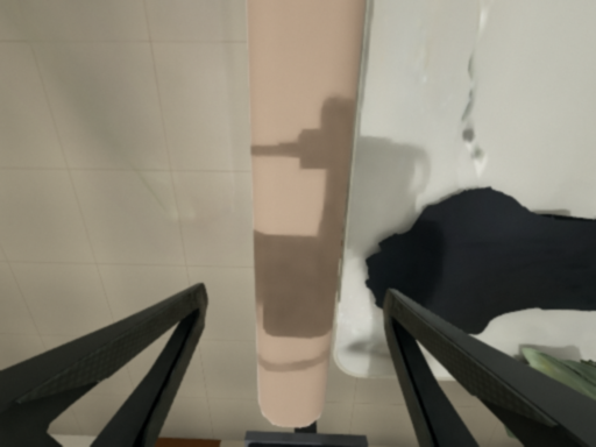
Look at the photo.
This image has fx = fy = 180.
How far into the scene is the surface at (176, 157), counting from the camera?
40 inches.
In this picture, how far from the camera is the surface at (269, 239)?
4 inches.
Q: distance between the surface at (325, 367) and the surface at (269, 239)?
4 inches.
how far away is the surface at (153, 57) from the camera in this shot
35 inches.
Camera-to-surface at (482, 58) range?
9 inches.
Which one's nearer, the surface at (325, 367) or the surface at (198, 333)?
The surface at (198, 333).
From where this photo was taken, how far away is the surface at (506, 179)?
10 inches.
